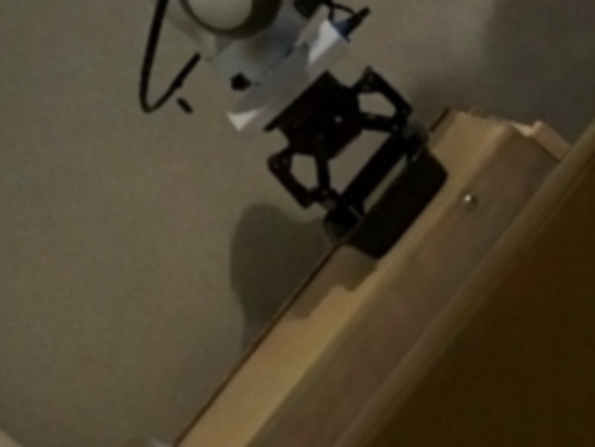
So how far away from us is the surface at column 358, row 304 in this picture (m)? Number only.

3.54

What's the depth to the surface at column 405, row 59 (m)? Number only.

3.96

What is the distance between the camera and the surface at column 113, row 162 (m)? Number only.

3.95

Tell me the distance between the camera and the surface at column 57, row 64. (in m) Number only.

3.93

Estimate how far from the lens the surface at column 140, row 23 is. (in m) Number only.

3.94

